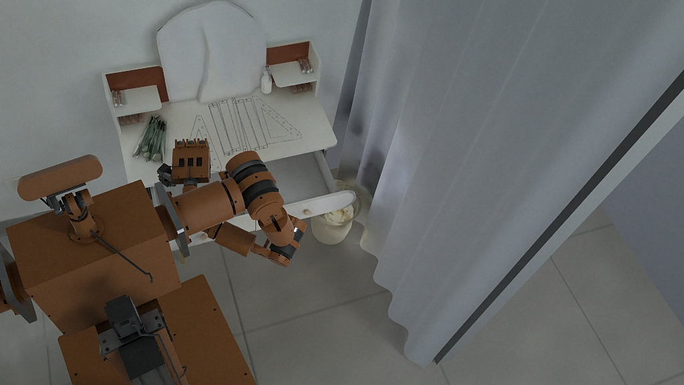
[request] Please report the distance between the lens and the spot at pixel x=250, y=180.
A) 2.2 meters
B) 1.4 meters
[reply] B
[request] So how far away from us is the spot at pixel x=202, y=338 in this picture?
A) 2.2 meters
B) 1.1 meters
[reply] A
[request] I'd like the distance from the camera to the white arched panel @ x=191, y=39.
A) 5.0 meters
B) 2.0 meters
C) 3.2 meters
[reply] B
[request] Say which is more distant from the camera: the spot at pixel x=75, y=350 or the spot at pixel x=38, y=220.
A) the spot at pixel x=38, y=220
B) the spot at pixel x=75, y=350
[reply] B
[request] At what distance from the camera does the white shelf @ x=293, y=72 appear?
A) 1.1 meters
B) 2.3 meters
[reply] B
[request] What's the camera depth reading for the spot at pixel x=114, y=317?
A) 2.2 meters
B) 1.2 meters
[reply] B
